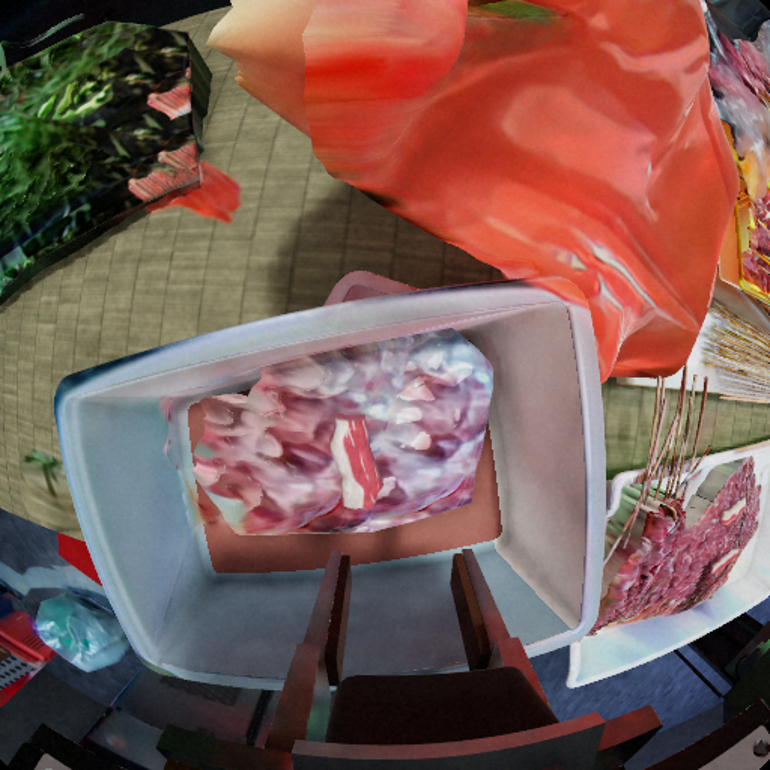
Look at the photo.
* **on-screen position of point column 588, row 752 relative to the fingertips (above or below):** below
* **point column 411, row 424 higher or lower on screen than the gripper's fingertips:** higher
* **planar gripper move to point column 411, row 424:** 1 centimetre right, then 3 centimetres up
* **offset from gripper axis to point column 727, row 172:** 22 centimetres right, then 20 centimetres up
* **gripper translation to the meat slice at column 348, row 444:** 2 centimetres left, then 2 centimetres up, then 7 centimetres forward
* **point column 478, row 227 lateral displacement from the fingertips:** 3 centimetres right
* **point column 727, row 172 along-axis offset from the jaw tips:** 6 centimetres
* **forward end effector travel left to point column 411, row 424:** 9 centimetres
